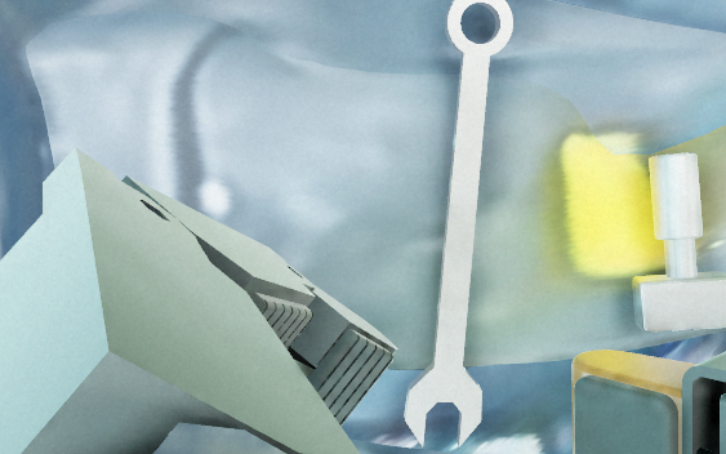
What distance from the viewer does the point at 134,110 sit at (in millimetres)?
158

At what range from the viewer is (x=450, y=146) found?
170 millimetres

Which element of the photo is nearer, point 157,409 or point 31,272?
point 157,409

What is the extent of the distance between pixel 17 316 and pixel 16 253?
0.018 m

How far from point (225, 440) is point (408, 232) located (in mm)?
140

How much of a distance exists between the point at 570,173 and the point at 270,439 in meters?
0.145

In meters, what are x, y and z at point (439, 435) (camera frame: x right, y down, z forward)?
(0.022, 0.058, 0.199)

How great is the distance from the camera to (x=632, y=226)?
0.564ft

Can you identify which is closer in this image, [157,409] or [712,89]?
[157,409]

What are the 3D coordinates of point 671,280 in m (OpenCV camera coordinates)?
(0.071, 0.012, 0.155)

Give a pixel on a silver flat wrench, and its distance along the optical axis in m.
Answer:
(458, 237), 0.164 m

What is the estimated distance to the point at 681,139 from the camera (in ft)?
0.557

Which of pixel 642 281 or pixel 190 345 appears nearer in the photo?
pixel 190 345

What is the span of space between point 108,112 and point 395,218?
6.8 centimetres

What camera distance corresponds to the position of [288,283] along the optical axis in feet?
0.358

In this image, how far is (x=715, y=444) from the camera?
125 mm

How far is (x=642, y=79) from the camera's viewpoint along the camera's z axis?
16.7 centimetres

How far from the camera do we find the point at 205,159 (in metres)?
0.163
